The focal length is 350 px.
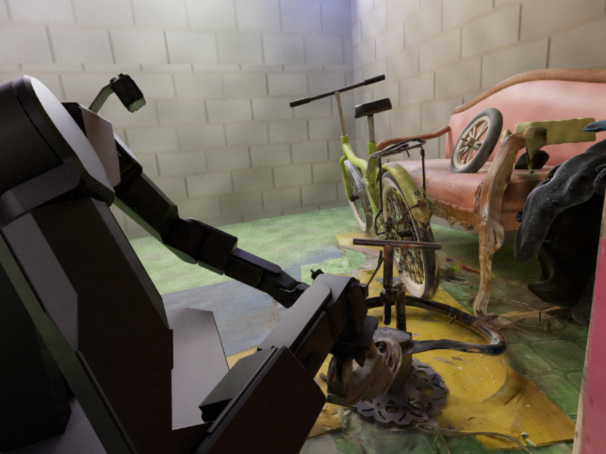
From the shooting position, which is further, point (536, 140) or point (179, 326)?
point (536, 140)

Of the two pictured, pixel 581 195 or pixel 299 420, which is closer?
pixel 299 420

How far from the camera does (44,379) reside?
0.51 metres

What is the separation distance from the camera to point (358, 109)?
4.476ft

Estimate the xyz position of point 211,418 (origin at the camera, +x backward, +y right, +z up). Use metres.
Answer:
(-0.375, -0.098, -0.208)

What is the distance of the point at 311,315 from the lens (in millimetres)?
461

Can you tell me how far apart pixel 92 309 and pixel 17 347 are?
1.037ft

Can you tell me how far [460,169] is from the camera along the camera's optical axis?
1373 millimetres

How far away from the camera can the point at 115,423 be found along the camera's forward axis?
0.885 ft

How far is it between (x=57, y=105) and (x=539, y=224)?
3.461 feet

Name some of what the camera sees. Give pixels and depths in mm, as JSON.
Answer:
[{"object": "brown power cord", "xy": [514, 439], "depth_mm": 745}, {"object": "green bicycle", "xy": [421, 230], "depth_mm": 1140}, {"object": "large curved dark tube", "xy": [497, 342], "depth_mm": 932}, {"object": "rusty metal contraption", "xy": [402, 380], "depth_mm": 919}]

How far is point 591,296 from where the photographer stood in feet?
3.44

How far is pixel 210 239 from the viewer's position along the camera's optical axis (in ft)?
3.20

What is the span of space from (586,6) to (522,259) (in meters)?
1.29

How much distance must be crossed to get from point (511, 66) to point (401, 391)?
1825 millimetres

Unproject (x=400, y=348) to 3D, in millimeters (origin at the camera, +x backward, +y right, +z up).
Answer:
(-793, 223, -279)

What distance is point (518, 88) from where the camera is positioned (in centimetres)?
162.5

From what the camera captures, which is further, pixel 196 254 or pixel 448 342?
pixel 196 254
